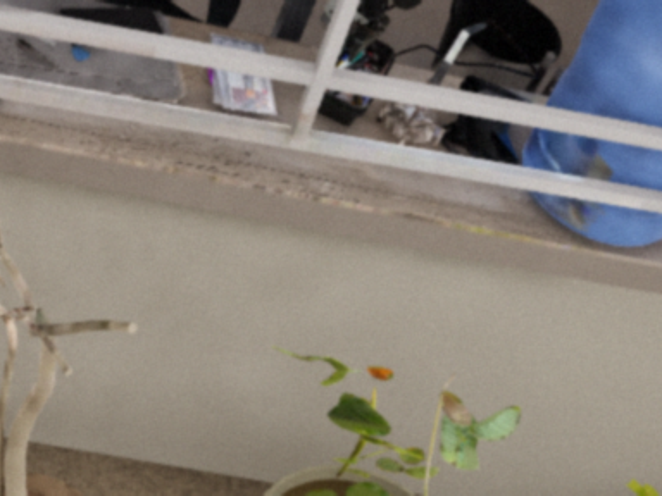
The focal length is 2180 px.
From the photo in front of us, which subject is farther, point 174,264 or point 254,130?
point 174,264

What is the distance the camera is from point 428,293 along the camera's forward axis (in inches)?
142.59

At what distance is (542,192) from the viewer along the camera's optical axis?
11.209 feet

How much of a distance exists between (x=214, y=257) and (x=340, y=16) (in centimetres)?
57.9

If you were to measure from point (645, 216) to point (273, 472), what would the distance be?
863 mm

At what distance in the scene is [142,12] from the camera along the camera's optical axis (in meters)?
3.586

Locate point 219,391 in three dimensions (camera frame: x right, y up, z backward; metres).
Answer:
(-0.192, -0.248, -3.768)

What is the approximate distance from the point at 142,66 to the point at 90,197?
9.45 inches

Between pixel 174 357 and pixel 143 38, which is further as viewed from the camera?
pixel 174 357

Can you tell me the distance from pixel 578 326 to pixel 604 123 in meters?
0.487

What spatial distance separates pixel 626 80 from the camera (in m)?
3.373

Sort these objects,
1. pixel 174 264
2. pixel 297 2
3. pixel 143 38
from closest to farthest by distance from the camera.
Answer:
1. pixel 143 38
2. pixel 174 264
3. pixel 297 2

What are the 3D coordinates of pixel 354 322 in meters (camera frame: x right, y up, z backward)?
(0.039, -0.126, -3.663)

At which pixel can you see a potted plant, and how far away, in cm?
[35, 398], 335.9 cm

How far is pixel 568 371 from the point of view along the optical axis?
3.780 meters

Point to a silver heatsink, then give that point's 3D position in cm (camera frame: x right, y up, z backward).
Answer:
(400, 111), at (11.4, 22.5, -358.0)

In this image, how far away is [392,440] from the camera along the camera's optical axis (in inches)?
153.00

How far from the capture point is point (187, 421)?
3819 millimetres

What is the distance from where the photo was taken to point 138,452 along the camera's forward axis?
152.42 inches
